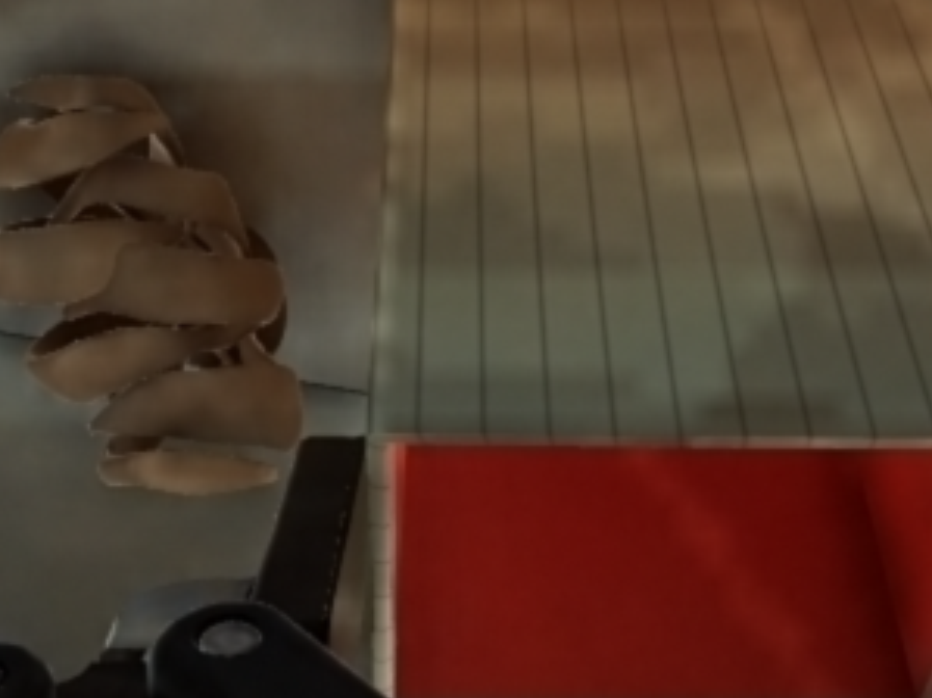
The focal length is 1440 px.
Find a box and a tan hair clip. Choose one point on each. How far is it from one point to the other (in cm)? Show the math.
Box: pixel (780, 253), depth ≈ 14.7 cm
Tan hair clip: pixel (166, 294), depth ≈ 19.3 cm
Difference in the image plane ≈ 7.4 cm
Depth difference = 19.3 - 14.7 = 4.6 cm
Distance = √(difference in the image plane² + depth difference²) = √(7.4² + 4.6²) = 8.7 cm
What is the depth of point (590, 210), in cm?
15.1
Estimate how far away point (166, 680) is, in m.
0.105
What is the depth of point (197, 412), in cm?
19.2
